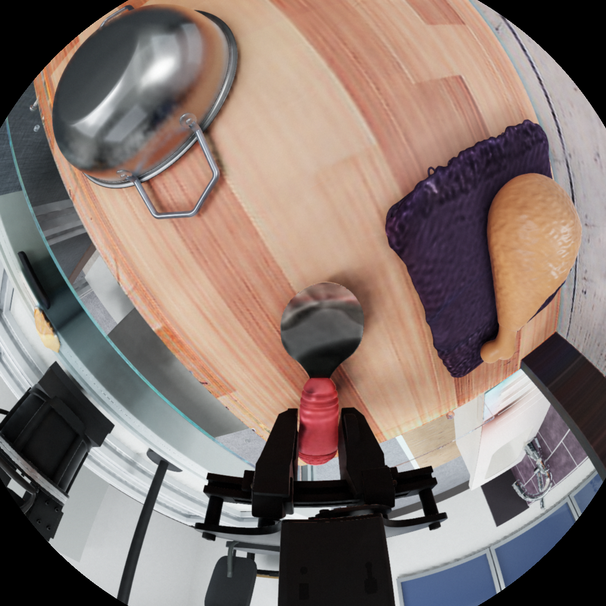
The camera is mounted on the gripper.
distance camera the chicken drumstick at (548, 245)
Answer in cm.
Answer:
Looks like 5.1 centimetres.
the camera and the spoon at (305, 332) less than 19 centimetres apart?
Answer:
yep
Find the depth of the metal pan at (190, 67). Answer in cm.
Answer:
4.6 centimetres from the camera.
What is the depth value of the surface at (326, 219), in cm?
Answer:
Close to 9.2 centimetres.
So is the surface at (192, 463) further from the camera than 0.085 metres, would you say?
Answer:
yep
